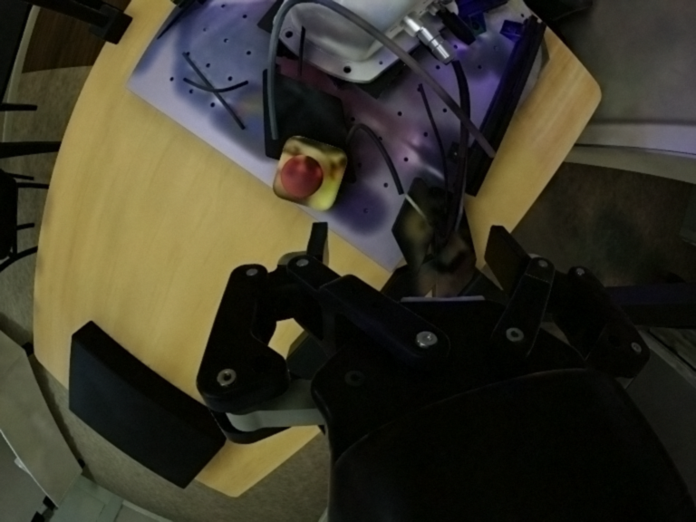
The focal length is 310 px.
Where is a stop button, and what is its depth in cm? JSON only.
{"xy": [301, 183], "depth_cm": 27.8}
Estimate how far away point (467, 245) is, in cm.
37.5
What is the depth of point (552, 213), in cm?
129.5
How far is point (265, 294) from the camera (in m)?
0.109
